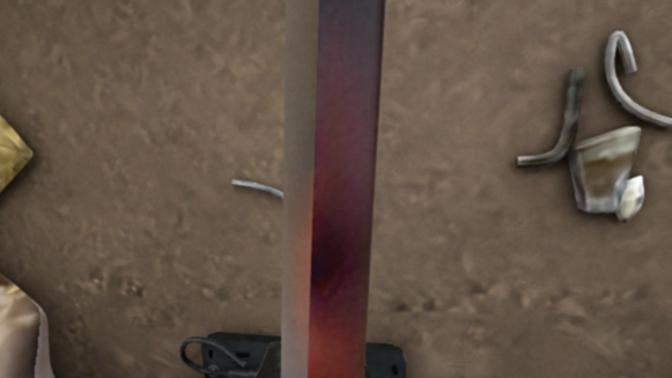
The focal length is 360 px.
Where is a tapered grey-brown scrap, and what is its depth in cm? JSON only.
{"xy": [596, 171], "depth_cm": 25.9}
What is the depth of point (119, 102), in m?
0.350
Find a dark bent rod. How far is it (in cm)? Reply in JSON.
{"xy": [569, 116], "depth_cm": 26.2}
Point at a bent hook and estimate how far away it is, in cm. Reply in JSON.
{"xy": [620, 94], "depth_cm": 25.2}
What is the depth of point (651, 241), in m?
0.273
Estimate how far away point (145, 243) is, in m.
0.376
